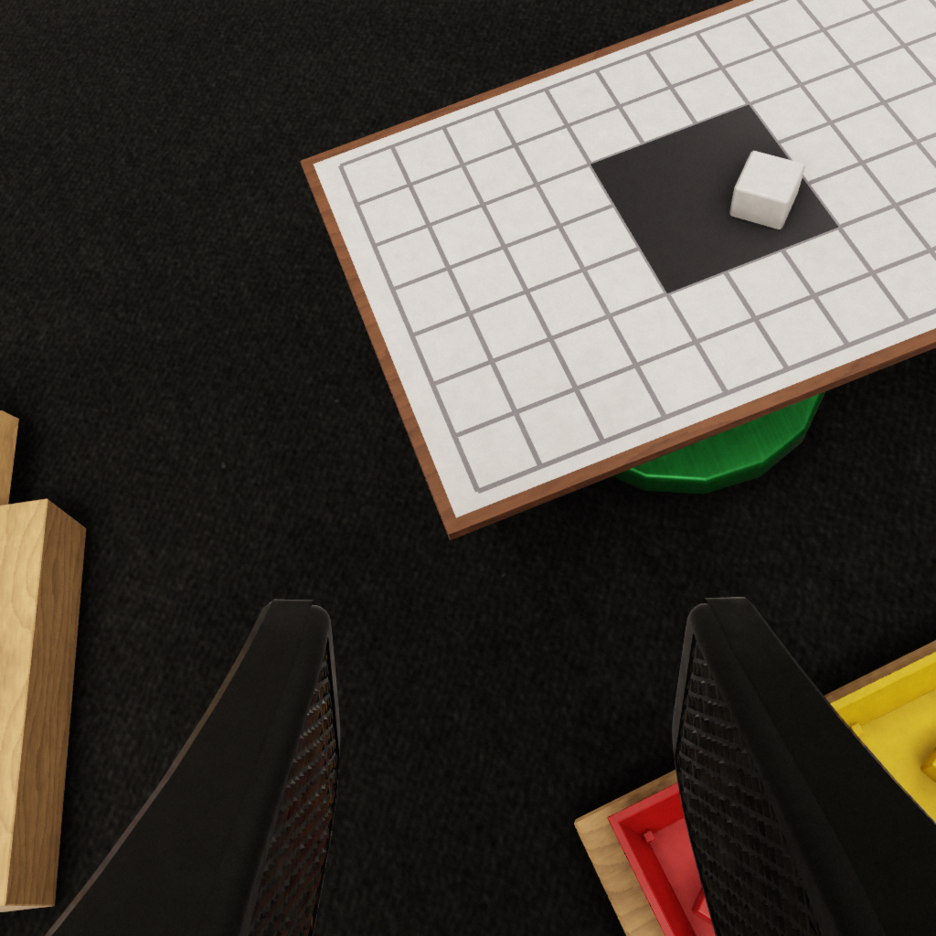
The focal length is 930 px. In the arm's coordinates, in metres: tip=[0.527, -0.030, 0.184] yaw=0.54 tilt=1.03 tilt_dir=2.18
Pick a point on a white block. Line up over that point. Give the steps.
White block: pixel (765, 186)
Going straight down, the gripper lands at: (563, 822)
Gap right in the image ≈ 0.063 m
Gap up in the image ≈ 0.150 m
Image right, in the arm's axes = (cos(yaw), sin(yaw)) = (cos(0.54), sin(0.54)) = (0.858, 0.514)
Image up, in the arm's axes = (-sin(yaw), cos(yaw)) = (-0.514, 0.858)
Move = gap right · image right + gap up · image up = 0.063 · (0.858, 0.514) + 0.150 · (-0.514, 0.858) = (-0.023, 0.161) m
Target = tip + move = (0.527, -0.030) + (-0.023, 0.161) = (0.504, 0.131) m
Distance to move = √((-0.023)² + 0.161²) = 0.163 m
Already lined up (within 0.02 m)? 0.163 ≥ 0.02, so no
